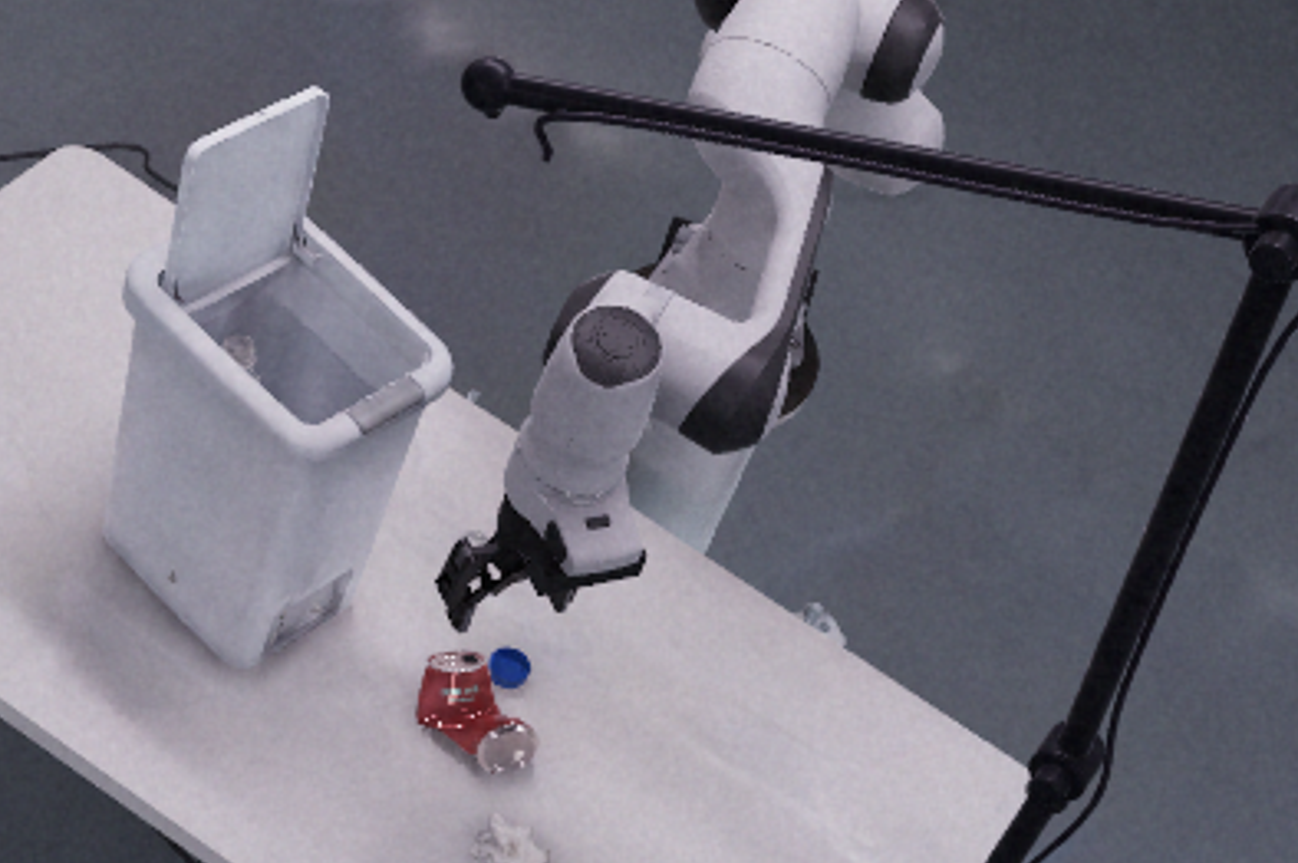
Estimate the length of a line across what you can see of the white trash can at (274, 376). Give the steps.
Actual size ≈ 26.3 cm
Endpoints: (128, 311), (411, 438)
Size in the image = √((411 − 128)² + (438 − 311)²) = 310 px
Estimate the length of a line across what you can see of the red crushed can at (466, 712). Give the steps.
Actual size ≈ 12.7 cm
Endpoints: (428, 657), (509, 773)
Size in the image = √((509 − 428)² + (773 − 657)²) = 141 px
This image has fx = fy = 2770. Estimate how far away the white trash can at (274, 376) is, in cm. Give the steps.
Depth = focal length × actual size / size in the image = 2770 × 26.3 / 310 = 235.0 cm
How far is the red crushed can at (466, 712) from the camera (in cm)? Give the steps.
Depth = focal length × actual size / size in the image = 2770 × 12.7 / 141 = 249.5 cm
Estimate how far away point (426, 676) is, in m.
2.49
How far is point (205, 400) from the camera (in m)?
2.33
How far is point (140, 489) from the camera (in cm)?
246.8
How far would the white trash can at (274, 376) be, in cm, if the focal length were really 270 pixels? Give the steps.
Depth = focal length × actual size / size in the image = 270 × 26.3 / 310 = 22.9 cm
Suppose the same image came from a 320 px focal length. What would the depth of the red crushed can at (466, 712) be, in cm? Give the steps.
Depth = focal length × actual size / size in the image = 320 × 12.7 / 141 = 28.8 cm
